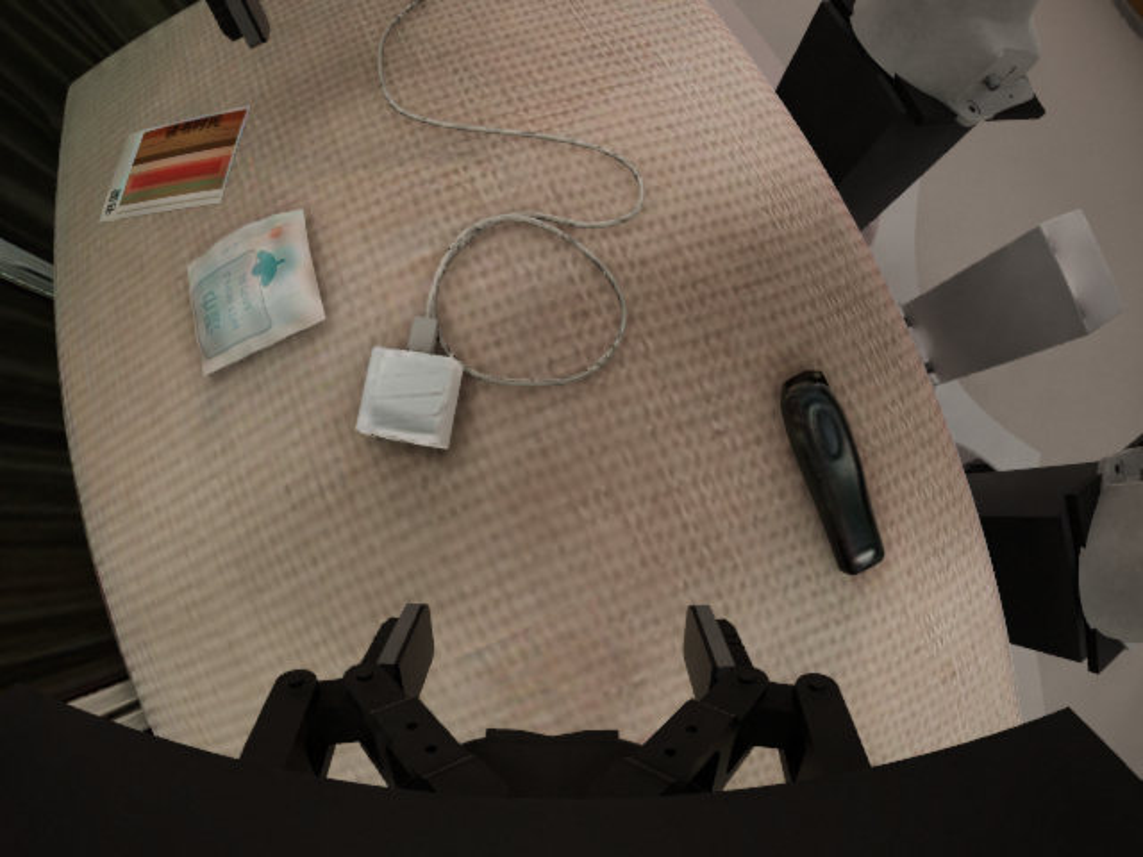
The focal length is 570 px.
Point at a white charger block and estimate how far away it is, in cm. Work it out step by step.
Pixel: (427, 386)
Edge pixels: (364, 388), (456, 405)
Apparent size = √((456 − 364)² + (405 − 388)²) = 94 px
True size ≈ 5.4 cm
Depth = focal length × true size / apparent size = 570 × 5.4 / 94 = 32.7 cm
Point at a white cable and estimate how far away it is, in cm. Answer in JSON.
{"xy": [525, 215], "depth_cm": 34.6}
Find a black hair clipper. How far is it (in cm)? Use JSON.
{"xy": [813, 415], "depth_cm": 31.0}
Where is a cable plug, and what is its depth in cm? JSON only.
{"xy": [424, 345], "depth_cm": 32.0}
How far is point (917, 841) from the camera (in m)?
0.023
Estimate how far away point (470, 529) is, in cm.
32.5
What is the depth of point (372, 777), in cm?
30.3
